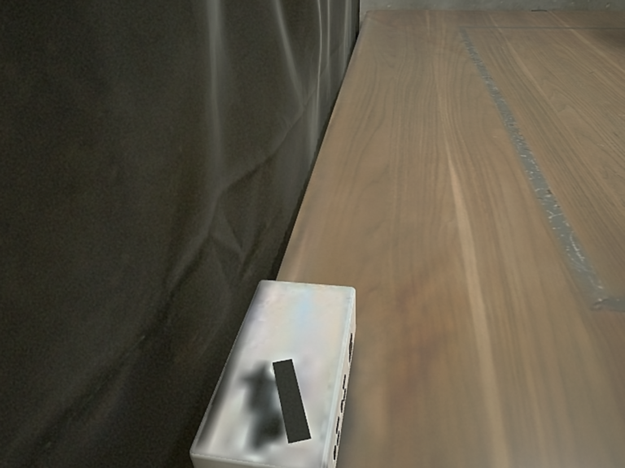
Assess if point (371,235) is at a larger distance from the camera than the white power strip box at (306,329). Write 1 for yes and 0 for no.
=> 1
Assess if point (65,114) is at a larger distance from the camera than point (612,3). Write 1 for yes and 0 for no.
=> 0
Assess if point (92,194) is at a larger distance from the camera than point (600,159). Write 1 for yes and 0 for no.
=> 0
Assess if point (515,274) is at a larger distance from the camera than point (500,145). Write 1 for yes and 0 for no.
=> 0
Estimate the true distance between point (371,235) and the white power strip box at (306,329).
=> About 7.5 inches, straight-line.
